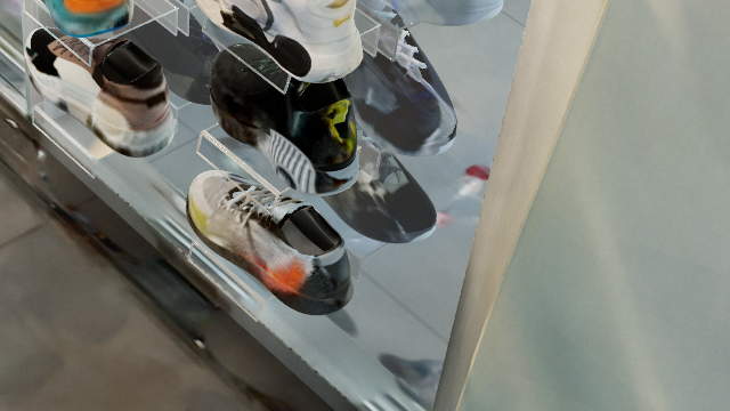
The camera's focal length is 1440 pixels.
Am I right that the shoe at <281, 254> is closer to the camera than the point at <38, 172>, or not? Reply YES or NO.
YES
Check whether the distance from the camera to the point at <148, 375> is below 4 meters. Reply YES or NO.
YES
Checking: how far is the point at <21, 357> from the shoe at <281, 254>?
0.42 meters
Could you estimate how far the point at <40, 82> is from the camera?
1.78 meters
